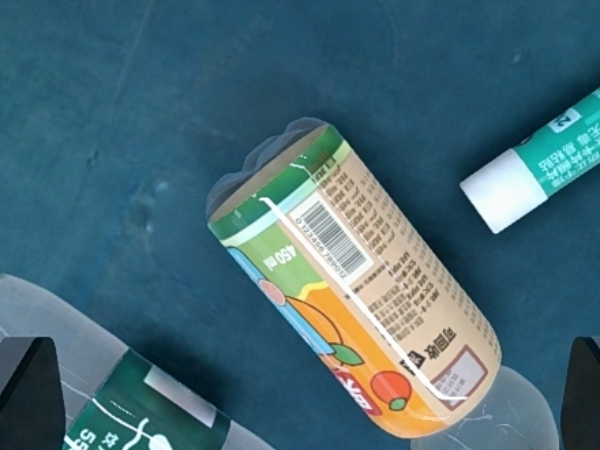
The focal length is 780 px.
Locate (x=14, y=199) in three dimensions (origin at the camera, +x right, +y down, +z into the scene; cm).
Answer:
(-12.5, -1.1, 34.0)

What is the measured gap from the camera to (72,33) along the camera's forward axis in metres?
0.320

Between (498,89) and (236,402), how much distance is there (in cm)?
18.1

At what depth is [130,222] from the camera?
339 mm

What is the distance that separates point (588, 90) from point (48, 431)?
25.9cm

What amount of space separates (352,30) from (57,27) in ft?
0.396

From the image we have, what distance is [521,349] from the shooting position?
34.3 centimetres

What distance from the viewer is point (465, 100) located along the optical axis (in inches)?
12.46

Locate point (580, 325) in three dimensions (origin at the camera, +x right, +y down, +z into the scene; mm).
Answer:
(122, 44, 338)

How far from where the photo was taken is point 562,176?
298mm

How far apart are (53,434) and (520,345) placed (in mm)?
255

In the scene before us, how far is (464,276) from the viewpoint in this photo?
0.336 m

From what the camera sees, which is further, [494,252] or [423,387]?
[494,252]

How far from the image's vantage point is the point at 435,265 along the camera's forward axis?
11.62 inches

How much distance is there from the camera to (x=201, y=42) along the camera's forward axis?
31.8 cm

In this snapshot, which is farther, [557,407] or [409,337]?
[557,407]

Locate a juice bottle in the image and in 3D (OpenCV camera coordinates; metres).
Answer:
(289,244), at (-0.004, 0.007, 0.273)

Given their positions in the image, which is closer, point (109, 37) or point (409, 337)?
point (409, 337)
